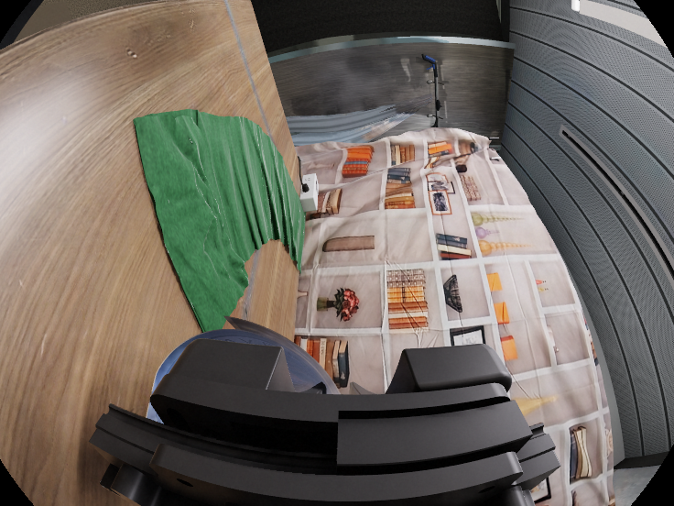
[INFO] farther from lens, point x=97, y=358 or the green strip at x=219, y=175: The green strip at x=219, y=175
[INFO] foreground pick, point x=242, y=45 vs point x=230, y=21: Point x=230, y=21
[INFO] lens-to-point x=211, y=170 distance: 35.3 cm
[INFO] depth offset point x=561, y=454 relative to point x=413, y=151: -68.5 cm
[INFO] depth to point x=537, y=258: 69.5 cm
